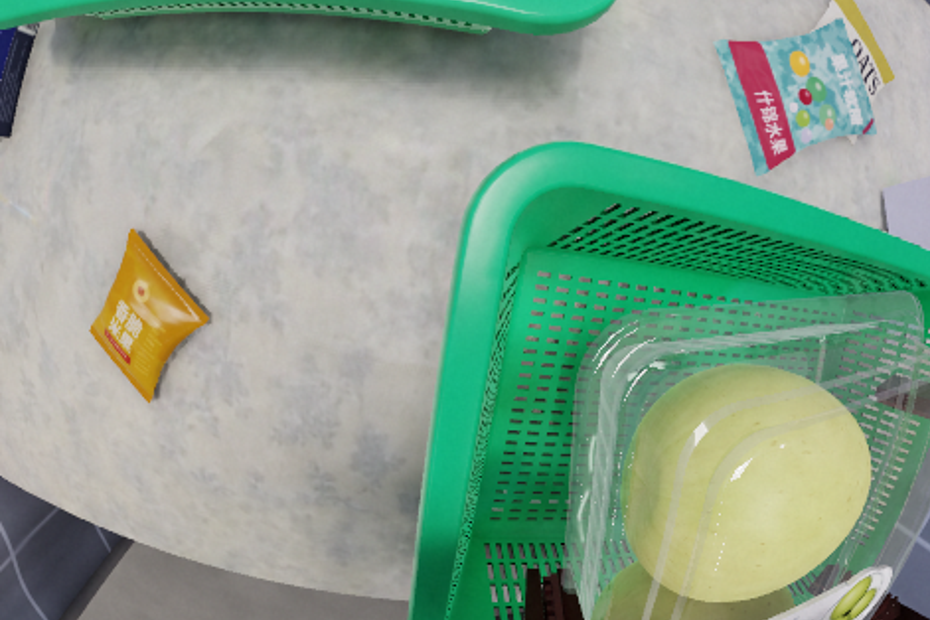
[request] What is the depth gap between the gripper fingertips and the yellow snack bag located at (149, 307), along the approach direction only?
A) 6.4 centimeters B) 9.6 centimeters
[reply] B)
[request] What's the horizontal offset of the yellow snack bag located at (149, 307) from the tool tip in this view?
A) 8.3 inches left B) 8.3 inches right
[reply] A)
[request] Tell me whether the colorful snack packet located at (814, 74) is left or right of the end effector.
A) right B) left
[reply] A)
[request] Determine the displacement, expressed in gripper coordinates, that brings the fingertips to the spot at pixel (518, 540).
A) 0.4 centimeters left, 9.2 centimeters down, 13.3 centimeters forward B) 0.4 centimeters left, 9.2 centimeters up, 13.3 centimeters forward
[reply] A)
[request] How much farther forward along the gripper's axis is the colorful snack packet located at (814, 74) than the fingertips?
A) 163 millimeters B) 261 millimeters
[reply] A)
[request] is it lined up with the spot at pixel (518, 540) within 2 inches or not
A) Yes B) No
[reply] B)
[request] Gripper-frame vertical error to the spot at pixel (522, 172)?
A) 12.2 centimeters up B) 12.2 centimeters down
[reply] A)
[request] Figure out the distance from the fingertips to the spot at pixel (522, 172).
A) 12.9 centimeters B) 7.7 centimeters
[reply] A)
